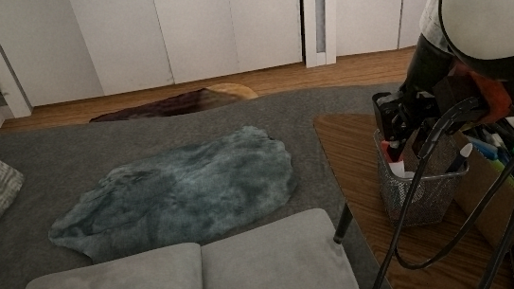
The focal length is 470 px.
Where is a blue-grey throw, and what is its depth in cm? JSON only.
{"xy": [175, 201], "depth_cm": 126.8}
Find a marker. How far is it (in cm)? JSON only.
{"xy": [491, 137], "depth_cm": 65.9}
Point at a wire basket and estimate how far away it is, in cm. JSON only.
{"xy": [415, 217], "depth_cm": 61.2}
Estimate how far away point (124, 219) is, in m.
1.243
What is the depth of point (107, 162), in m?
1.468
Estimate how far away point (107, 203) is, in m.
1.280
